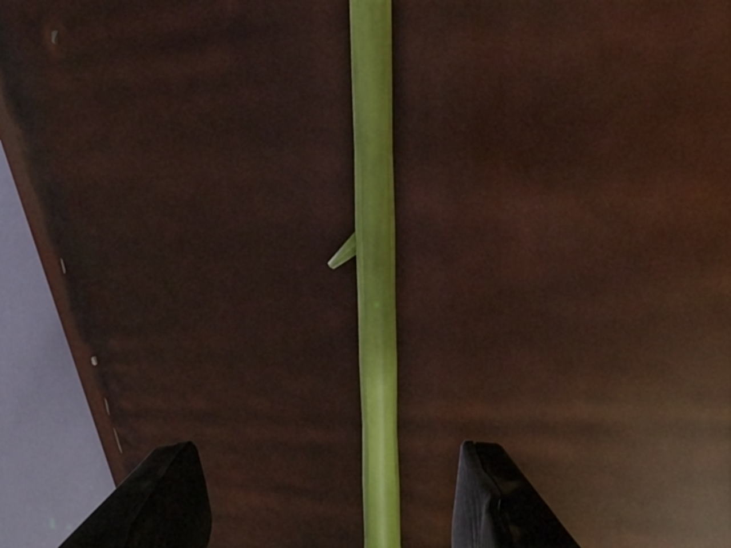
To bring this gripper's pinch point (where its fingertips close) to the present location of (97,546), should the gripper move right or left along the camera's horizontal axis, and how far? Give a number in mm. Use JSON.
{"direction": "left", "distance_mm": 19}

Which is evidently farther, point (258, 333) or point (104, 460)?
point (104, 460)

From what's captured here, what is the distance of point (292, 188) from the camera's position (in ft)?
0.44

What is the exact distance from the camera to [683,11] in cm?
9.7

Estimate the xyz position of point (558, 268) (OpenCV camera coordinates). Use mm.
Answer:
(29, -1, 118)

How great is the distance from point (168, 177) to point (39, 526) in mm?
158

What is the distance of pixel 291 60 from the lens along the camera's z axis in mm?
125

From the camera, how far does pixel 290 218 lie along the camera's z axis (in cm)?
13.6

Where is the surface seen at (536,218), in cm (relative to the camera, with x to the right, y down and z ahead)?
(2.6, -0.8, 11.6)

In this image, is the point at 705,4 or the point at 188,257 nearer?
the point at 705,4

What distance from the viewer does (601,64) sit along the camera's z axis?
104 mm

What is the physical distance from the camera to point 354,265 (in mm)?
134

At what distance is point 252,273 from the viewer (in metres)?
0.14

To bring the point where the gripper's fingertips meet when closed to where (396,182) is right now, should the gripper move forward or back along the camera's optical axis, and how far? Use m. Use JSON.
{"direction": "forward", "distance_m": 0.033}

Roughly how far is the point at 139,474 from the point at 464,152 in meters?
0.07

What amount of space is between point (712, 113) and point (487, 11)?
0.109 ft

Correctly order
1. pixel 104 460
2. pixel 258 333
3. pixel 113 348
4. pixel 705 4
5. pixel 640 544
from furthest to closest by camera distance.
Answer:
pixel 104 460
pixel 113 348
pixel 258 333
pixel 640 544
pixel 705 4

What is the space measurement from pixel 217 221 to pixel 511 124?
0.195ft

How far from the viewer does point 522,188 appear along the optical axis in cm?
11.5

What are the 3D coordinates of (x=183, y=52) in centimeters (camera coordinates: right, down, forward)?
(-3.1, -3.8, 13.3)

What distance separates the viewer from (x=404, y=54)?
0.12 meters

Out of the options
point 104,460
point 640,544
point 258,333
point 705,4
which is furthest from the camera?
point 104,460

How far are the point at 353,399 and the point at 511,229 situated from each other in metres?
0.05

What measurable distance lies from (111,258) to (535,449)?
0.09m

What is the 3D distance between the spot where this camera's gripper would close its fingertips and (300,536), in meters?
0.08

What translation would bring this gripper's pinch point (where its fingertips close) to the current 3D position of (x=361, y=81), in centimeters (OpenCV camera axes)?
(0.4, -4.9, 0.5)

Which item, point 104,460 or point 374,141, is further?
point 104,460
